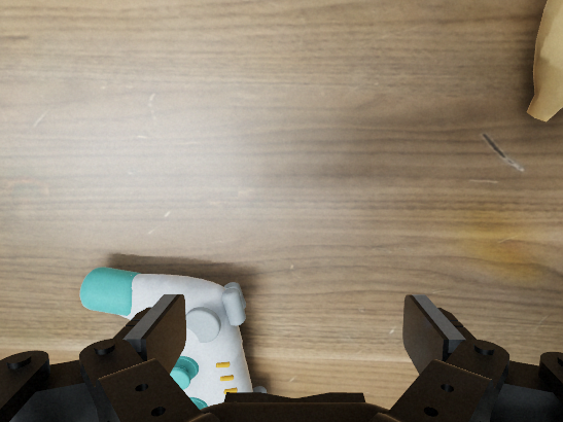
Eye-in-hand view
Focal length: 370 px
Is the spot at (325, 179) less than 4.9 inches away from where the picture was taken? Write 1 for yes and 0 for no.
0
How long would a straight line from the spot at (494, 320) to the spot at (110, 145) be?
Roughly 11.8 inches
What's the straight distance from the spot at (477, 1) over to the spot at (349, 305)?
Roughly 8.3 inches
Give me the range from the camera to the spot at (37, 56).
Roughly 8.9 inches
